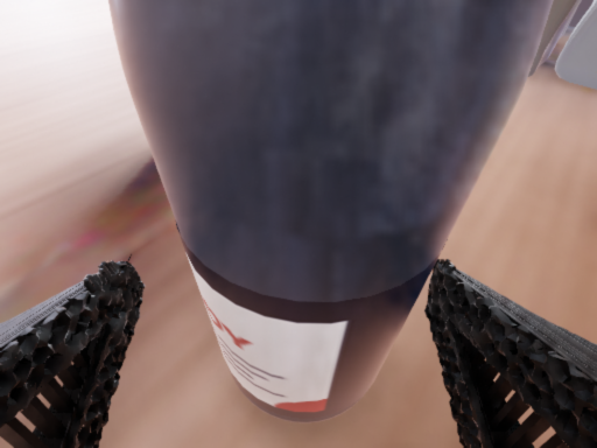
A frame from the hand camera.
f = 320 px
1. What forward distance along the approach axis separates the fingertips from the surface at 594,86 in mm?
~269 millimetres
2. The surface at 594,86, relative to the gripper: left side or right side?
Right
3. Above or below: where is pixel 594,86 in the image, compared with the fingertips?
Above
